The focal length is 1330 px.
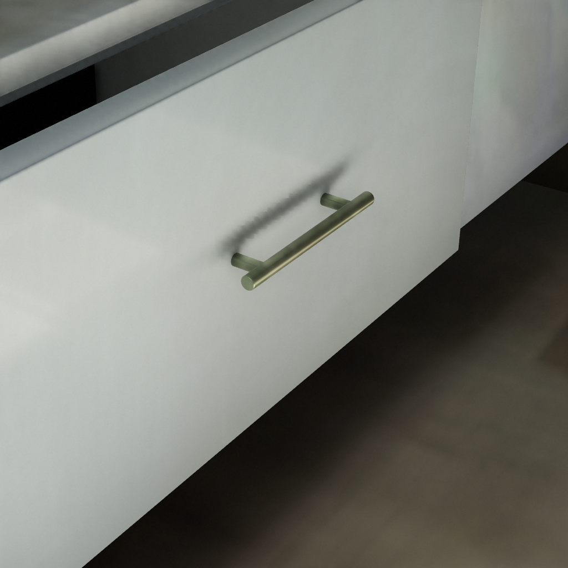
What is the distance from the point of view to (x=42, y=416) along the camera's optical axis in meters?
0.67

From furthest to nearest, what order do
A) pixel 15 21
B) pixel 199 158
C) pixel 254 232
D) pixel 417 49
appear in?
pixel 417 49, pixel 254 232, pixel 199 158, pixel 15 21

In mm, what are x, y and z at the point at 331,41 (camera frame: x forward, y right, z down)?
(798, 28, -145)

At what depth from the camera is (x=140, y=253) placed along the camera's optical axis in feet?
2.29

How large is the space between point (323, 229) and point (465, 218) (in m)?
0.31

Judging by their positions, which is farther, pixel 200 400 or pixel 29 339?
pixel 200 400

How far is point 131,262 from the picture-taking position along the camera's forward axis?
69.4 centimetres

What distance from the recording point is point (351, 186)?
34.49 inches

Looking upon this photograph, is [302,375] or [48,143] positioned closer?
[48,143]

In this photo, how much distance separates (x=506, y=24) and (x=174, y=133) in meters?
0.43

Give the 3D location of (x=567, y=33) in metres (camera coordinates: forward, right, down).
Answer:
(1.154, 0.246, -0.217)

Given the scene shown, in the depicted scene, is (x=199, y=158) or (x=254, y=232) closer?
(x=199, y=158)

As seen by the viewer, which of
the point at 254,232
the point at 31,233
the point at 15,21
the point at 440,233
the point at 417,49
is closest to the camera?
the point at 31,233

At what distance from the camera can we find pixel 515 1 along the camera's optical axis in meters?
1.04

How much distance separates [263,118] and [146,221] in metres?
0.11

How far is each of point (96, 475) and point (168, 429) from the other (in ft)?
0.21

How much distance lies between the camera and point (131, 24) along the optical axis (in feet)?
2.28

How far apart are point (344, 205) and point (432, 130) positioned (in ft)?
0.49

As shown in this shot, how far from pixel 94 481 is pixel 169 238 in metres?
0.14

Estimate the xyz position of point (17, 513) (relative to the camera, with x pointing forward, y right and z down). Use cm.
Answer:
(67.7, -13.6, 11.7)

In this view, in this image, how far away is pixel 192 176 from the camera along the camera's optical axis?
717 millimetres

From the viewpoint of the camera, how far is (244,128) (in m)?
0.75

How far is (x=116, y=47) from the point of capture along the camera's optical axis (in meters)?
0.69
